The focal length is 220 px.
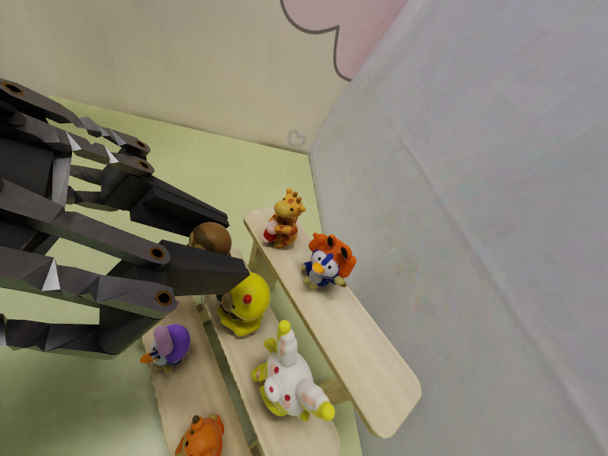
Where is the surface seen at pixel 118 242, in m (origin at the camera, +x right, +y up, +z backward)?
(-0.065, -0.005, -0.078)

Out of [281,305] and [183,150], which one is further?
[183,150]

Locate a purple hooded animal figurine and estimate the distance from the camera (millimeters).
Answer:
(166, 348), 164 millimeters

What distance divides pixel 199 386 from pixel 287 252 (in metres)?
0.145

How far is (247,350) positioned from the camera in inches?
7.37

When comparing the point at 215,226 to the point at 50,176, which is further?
the point at 215,226

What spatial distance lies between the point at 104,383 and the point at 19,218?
25.1 centimetres

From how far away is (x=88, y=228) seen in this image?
0.073m

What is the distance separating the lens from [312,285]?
0.183 metres

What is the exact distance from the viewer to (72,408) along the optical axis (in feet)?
0.664

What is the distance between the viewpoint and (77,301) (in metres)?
0.085

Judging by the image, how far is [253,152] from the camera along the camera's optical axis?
58.0 cm

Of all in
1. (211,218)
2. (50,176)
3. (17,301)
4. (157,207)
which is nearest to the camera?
(50,176)

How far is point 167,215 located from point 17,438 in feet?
0.790

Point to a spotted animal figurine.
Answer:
(282, 219)

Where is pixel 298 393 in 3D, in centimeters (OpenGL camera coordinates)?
(-0.3, -9.6, -13.0)

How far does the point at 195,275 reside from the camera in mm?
108

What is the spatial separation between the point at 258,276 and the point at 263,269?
3.23 inches

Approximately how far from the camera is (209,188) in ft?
1.452
